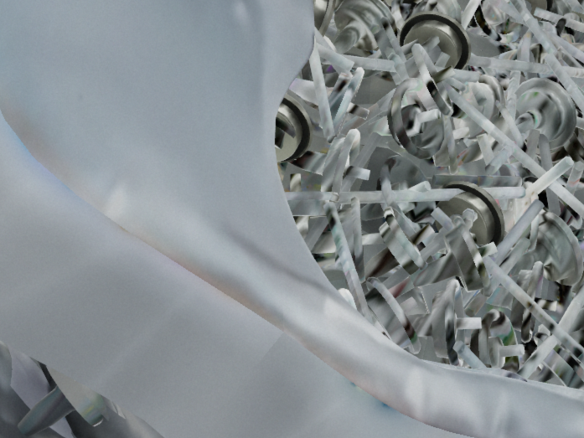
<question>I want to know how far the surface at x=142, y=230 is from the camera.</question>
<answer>373 millimetres</answer>
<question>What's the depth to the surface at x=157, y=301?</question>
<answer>378 millimetres</answer>
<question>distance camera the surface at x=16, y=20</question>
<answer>357 millimetres</answer>
